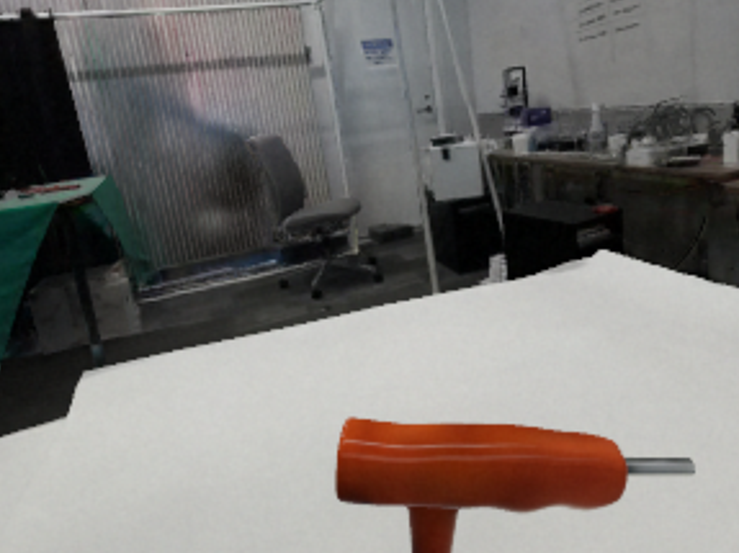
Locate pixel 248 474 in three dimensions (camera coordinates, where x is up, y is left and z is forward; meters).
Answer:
(-0.134, 0.076, 0.401)

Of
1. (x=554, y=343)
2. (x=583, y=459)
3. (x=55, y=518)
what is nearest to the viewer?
(x=583, y=459)

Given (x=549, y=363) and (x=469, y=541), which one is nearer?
(x=469, y=541)

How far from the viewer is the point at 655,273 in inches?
22.54

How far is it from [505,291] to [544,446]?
1.624 ft

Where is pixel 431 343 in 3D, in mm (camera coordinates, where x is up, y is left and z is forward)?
(-66, -67, 534)

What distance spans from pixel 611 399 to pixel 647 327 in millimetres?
127

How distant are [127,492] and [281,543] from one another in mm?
135

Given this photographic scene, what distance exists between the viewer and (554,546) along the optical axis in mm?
292

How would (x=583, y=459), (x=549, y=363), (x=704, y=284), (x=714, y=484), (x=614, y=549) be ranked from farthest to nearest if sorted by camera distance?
(x=704, y=284) → (x=549, y=363) → (x=714, y=484) → (x=614, y=549) → (x=583, y=459)

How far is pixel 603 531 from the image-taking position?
0.965 feet

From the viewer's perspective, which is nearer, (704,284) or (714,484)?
(714,484)

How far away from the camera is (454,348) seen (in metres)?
0.52

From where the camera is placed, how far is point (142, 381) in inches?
22.14

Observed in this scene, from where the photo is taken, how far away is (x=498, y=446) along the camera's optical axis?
5.41 inches

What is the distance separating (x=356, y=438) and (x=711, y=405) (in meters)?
0.34

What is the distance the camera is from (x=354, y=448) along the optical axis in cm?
14.0

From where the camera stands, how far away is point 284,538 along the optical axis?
1.112 ft

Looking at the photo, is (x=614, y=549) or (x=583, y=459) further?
(x=614, y=549)

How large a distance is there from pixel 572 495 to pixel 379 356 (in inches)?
15.52

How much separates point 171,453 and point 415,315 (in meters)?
0.26

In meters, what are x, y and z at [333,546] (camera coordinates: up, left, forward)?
(-0.149, 0.015, 0.326)

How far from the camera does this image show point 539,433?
142 mm
